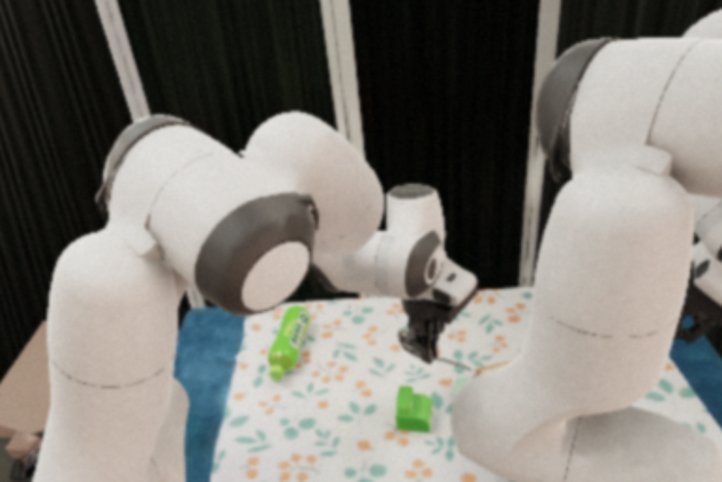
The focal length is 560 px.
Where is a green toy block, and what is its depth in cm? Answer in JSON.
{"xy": [415, 407], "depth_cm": 105.6}
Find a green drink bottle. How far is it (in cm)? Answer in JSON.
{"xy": [295, 327], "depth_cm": 127.7}
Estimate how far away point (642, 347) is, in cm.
42.6
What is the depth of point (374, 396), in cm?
114.4
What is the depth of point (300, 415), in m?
1.127
